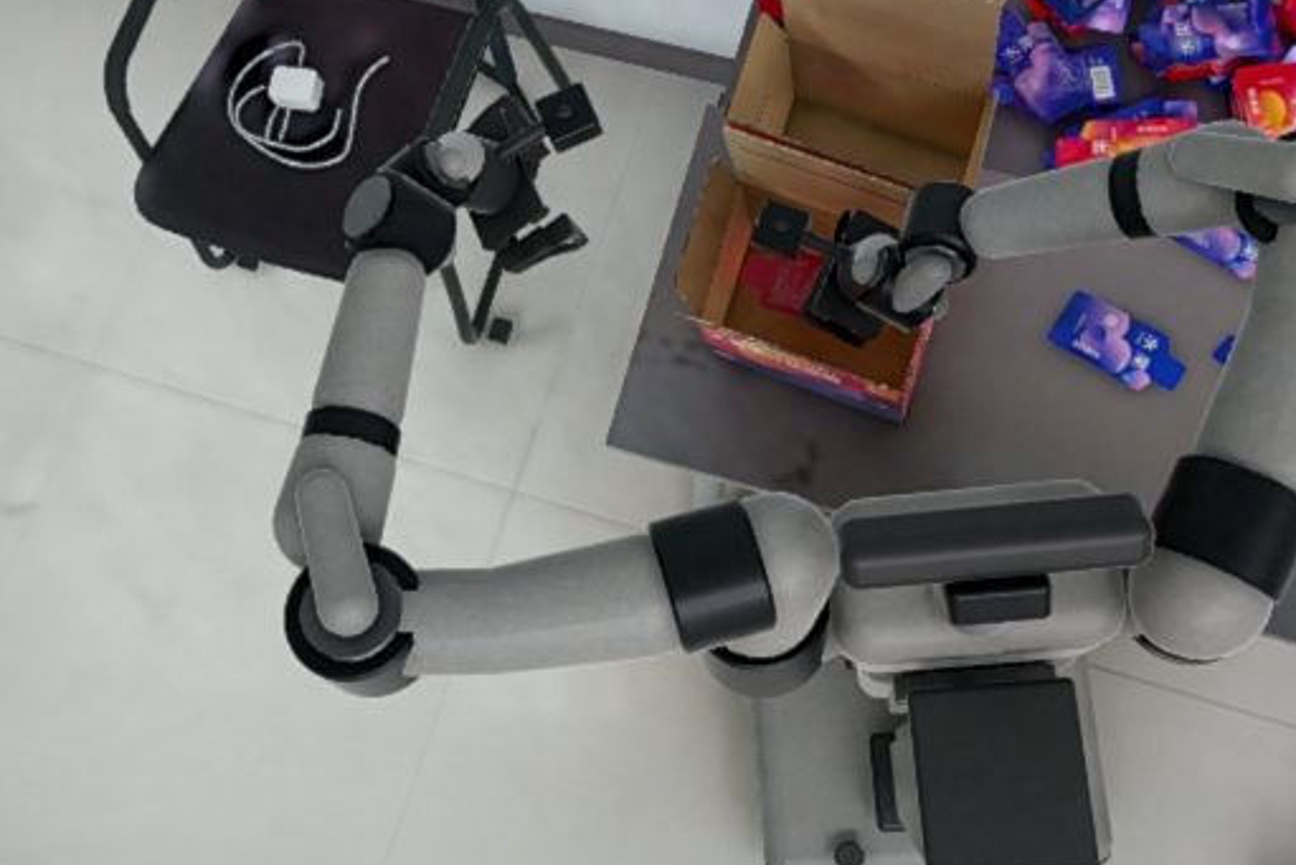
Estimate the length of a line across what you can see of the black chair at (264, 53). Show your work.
True size ≈ 60.9 cm
Opposite edges: (106, 53), (552, 53)
Size in the image = 552 − 106 = 446 px
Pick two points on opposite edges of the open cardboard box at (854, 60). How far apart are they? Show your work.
True size ≈ 25.0 cm
Opposite edges: (753, 26), (994, 108)
Size in the image = √((994 − 753)² + (108 − 26)²) = 255 px
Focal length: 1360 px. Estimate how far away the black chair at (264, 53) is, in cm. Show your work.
Depth = focal length × true size ÷ size in the image = 1360 × 60.9 ÷ 446 = 185.7 cm
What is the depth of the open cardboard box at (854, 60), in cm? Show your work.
Depth = focal length × true size ÷ size in the image = 1360 × 25.0 ÷ 255 = 133.3 cm
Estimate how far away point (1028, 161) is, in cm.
147.1
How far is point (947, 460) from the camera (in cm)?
140.7
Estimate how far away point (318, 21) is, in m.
2.008
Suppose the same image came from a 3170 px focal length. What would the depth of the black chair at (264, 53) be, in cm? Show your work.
Depth = focal length × true size ÷ size in the image = 3170 × 60.9 ÷ 446 = 432.9 cm
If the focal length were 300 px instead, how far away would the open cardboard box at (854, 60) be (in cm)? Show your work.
Depth = focal length × true size ÷ size in the image = 300 × 25.0 ÷ 255 = 29.4 cm
